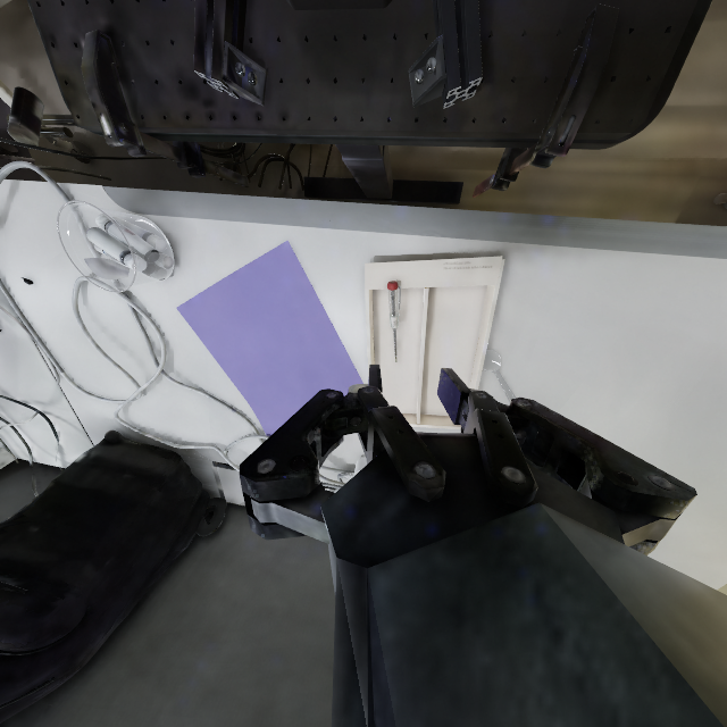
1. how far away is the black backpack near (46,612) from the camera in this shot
14.1 inches
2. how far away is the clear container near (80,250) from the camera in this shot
13.7 inches
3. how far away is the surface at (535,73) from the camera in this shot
9.0 inches
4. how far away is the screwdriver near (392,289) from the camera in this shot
12.7 inches
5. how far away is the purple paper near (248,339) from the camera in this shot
17.3 inches
